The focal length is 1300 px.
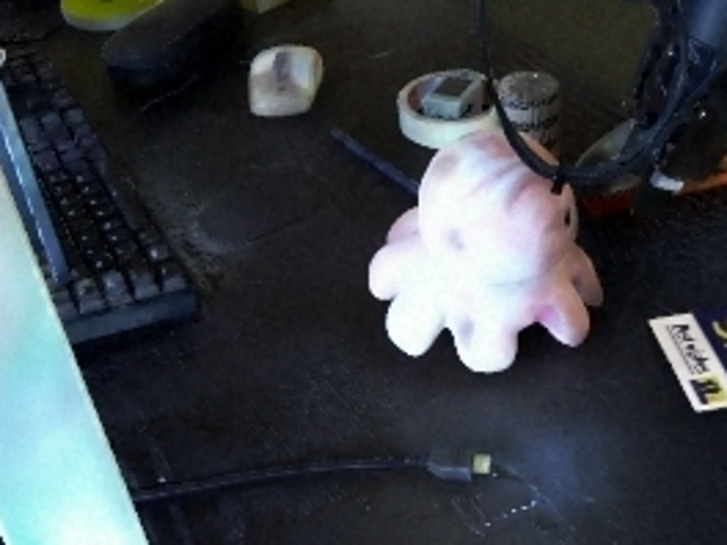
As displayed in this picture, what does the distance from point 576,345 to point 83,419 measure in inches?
18.74

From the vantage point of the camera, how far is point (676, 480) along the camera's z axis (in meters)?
0.76

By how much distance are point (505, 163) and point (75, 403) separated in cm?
43.3

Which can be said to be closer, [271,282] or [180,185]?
[271,282]

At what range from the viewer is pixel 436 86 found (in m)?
1.09

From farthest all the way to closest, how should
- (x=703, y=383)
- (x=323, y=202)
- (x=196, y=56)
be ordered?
(x=196, y=56)
(x=323, y=202)
(x=703, y=383)

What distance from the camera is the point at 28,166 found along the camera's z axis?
76.3cm

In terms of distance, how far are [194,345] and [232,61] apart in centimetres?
41.6

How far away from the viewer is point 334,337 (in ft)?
2.94

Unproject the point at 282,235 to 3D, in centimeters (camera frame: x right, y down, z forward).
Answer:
(-6.1, -2.9, 100.0)

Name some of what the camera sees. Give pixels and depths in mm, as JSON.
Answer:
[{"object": "black video cable", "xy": [447, 466], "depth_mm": 774}]

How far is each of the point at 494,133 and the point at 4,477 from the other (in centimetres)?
48.0

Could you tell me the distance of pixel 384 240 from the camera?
982mm

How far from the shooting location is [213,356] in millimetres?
894

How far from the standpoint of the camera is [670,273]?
91.6cm

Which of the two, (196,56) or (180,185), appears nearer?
(180,185)

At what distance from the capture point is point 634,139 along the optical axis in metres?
0.86

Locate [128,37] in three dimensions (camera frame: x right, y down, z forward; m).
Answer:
(-0.218, -0.218, 1.205)
